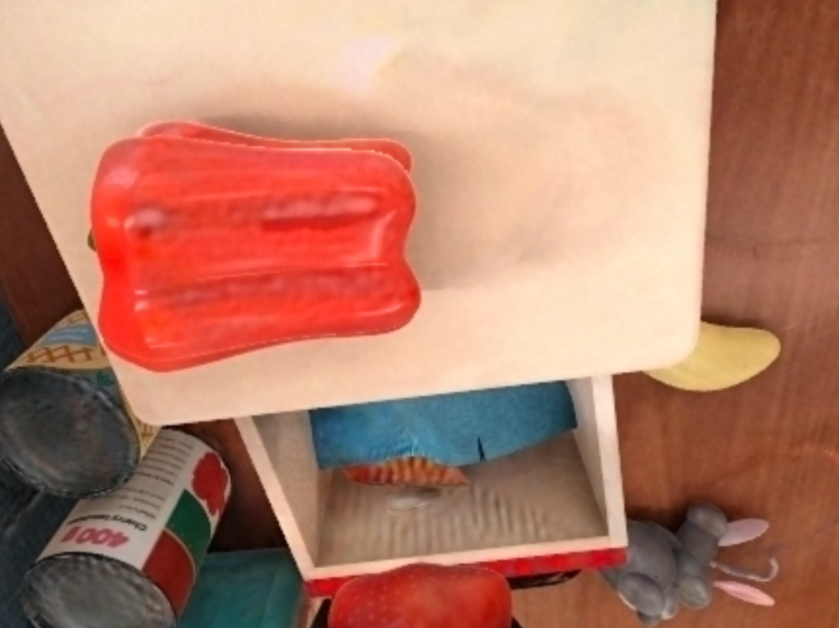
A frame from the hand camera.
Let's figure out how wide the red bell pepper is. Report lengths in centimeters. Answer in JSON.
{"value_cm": 5.3}
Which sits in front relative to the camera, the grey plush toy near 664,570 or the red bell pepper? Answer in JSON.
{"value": "red bell pepper"}
